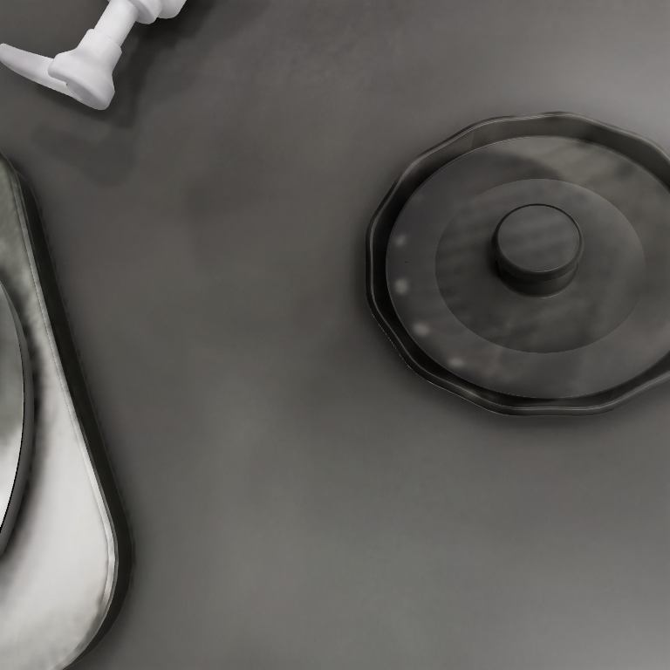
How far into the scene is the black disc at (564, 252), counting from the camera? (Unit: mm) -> roughly 171 millimetres
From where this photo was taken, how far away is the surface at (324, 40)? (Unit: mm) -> roughly 229 millimetres
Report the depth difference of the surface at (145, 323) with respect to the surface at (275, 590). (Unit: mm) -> roughly 30 millimetres
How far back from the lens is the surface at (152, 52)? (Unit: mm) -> roughly 243 millimetres
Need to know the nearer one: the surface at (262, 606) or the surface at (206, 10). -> the surface at (262, 606)
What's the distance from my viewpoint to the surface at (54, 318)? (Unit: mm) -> roughly 212 millimetres
